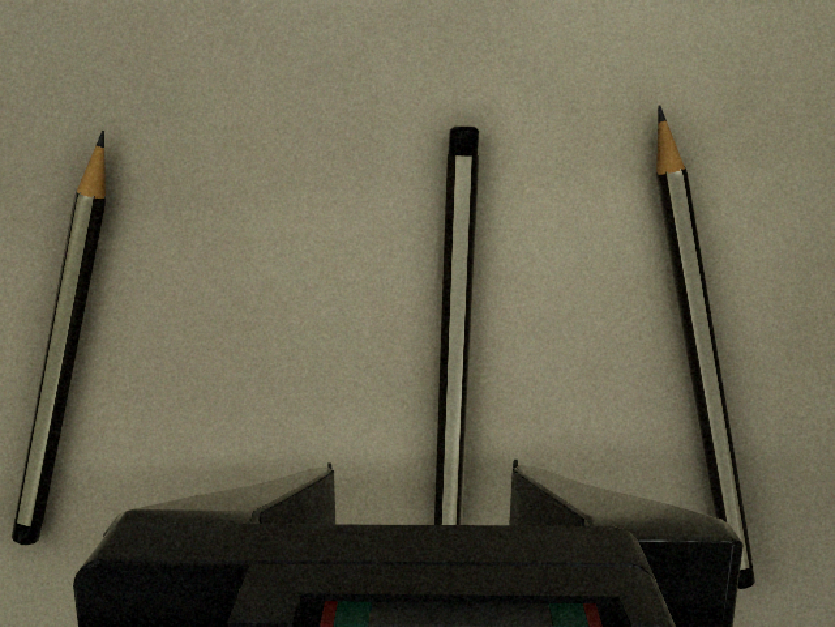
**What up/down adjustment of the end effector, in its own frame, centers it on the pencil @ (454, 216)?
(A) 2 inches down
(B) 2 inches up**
(B)

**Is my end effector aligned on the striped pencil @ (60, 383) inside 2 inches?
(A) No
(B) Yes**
(A)

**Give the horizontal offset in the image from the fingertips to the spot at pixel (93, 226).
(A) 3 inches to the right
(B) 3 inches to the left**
(B)

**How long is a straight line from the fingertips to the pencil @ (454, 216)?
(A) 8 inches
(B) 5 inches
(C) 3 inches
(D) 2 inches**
(C)

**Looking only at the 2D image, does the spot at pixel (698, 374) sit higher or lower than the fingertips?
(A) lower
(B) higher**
(B)

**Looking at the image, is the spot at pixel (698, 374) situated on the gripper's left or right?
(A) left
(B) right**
(B)

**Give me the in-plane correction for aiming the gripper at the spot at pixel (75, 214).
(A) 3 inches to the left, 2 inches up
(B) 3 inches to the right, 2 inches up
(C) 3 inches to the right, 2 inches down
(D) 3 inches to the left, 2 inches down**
(A)

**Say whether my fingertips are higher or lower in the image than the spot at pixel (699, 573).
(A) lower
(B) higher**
(B)

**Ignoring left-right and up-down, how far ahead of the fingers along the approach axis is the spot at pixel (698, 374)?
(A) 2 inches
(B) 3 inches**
(A)

